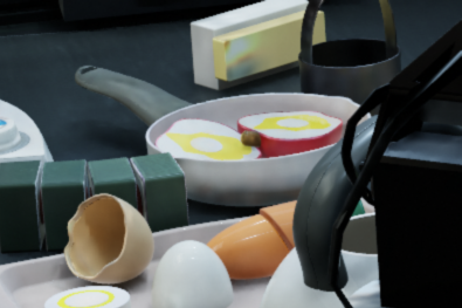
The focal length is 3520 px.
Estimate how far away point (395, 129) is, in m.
1.25
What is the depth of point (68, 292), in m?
1.62
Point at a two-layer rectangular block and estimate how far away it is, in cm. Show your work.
Location: (243, 60)
Opposite edges: (254, 24), (267, 70)
Apparent size = sqrt((267 - 254)^2 + (70 - 24)^2) = 48 px
True size: about 2.7 cm
Depth = focal length * true size / apparent size = 3520 * 2.7 / 48 = 198.0 cm
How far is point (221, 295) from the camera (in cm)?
164.7
